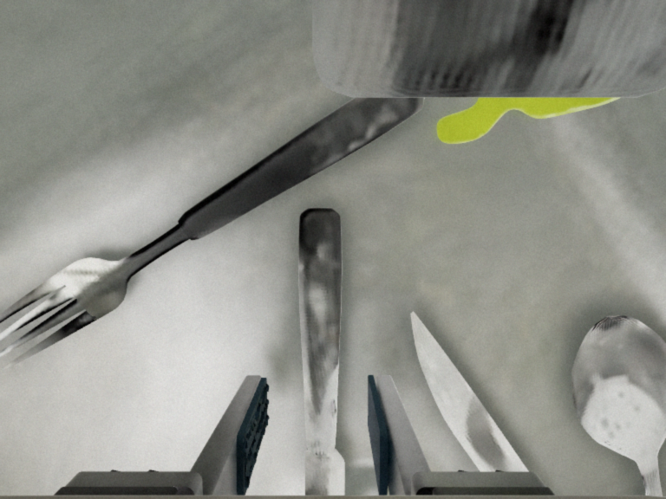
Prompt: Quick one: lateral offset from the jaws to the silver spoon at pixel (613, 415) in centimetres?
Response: right 11.7 centimeters

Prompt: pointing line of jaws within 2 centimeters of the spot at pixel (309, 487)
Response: nope

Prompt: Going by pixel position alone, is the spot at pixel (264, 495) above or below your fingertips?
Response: below

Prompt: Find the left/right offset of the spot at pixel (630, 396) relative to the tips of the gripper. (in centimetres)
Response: right 12.4 centimeters

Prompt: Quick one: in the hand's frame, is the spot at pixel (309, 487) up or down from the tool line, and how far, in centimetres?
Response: down 4.1 centimeters

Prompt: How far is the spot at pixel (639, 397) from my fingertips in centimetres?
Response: about 12.7 centimeters

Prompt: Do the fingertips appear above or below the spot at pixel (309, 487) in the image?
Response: above

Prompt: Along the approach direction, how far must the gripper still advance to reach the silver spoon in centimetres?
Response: about 0.7 centimeters

